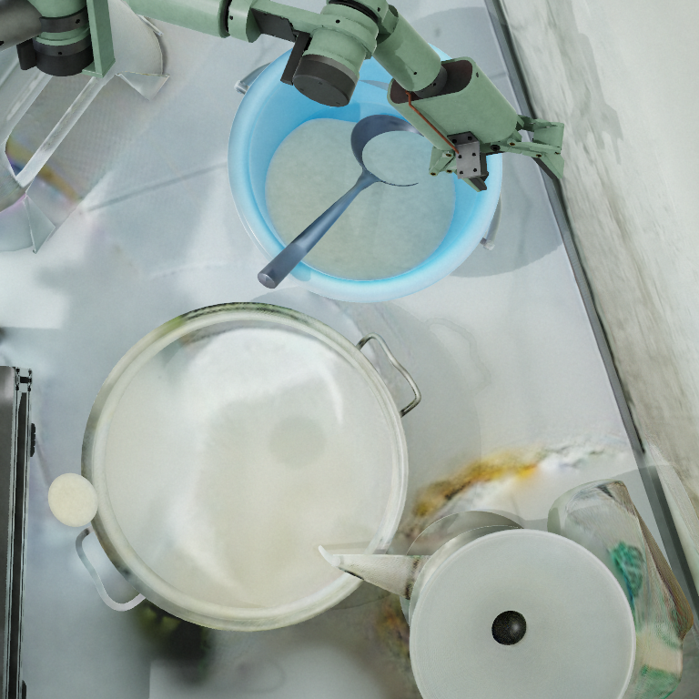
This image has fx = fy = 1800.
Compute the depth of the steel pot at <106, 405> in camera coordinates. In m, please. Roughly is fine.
2.3 metres
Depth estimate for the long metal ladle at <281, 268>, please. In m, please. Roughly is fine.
2.1 metres
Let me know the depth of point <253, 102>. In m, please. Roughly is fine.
2.2 metres
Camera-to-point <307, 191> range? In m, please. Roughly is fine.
2.4 metres
